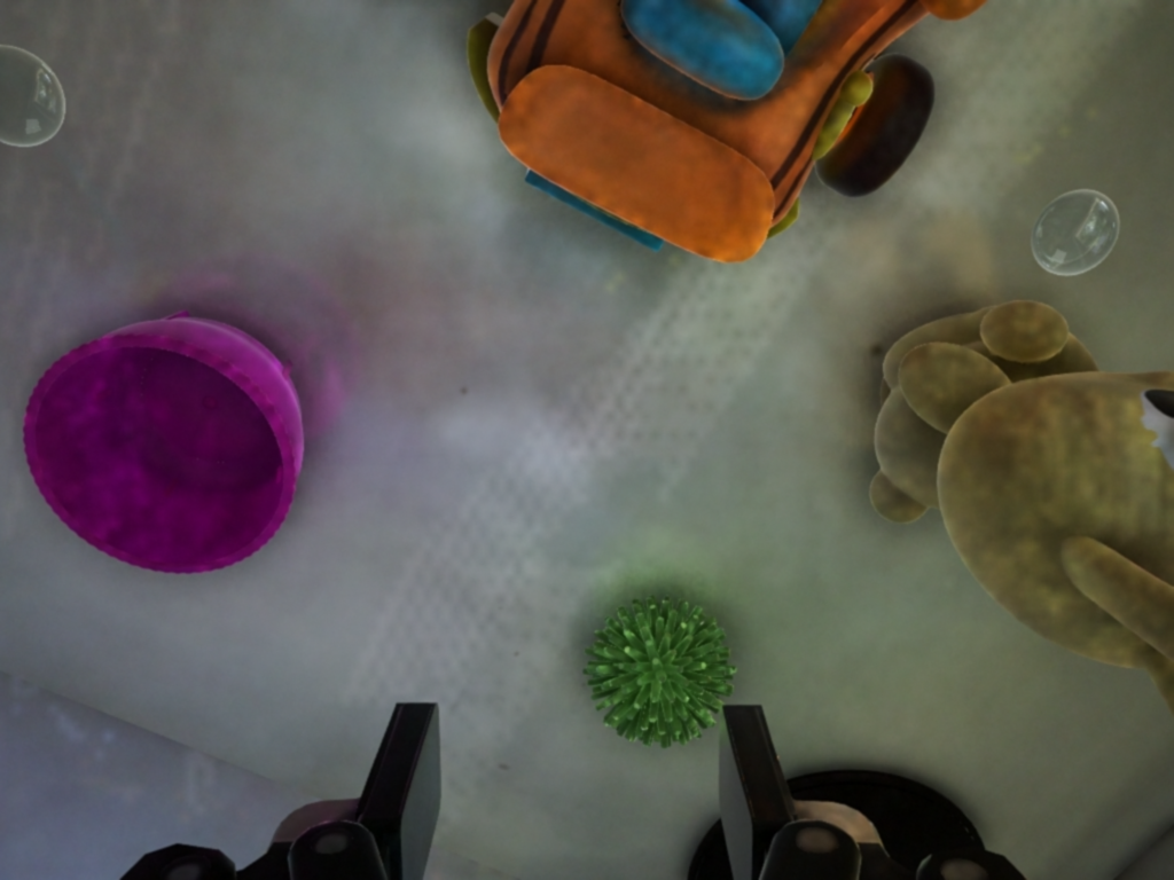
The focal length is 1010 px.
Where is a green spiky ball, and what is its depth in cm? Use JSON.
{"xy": [666, 683], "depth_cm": 25.4}
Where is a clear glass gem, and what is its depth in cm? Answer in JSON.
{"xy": [1085, 229], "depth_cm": 22.6}
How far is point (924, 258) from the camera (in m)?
0.238
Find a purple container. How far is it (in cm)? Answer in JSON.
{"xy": [218, 520], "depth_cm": 25.2}
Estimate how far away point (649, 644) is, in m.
0.249
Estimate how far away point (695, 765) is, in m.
0.307
